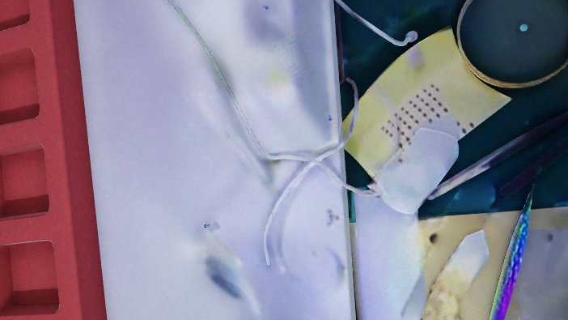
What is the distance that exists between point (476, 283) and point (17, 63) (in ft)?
1.335

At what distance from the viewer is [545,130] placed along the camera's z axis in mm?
362

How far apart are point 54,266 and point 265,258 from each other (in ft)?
0.589

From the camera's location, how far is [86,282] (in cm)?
37.7

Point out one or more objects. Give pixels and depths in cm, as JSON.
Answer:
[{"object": "thin dark pointed strip", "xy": [565, 144], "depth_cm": 35.9}, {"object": "white cable", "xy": [252, 134], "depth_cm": 35.1}, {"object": "purple blue tweezers", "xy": [500, 309], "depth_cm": 37.0}, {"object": "yellow dotted sheet", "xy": [392, 104], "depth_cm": 39.1}, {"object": "small white sheet", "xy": [423, 168], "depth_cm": 38.9}]

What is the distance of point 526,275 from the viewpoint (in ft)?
1.205

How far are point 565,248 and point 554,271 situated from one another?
0.019m

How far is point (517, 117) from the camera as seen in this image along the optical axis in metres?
0.373

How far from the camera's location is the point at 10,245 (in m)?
0.410

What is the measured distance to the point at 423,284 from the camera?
1.282 ft

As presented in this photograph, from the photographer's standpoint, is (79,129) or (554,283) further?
(79,129)

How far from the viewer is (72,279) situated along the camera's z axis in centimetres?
36.9

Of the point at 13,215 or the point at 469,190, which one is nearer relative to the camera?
the point at 469,190

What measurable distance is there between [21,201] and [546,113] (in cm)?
41.7

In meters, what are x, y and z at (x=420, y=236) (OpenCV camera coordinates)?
(0.107, 0.060, 0.391)

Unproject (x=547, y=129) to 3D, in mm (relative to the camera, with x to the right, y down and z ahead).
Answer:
(192, -22, 361)

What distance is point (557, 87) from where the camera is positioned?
1.194 feet
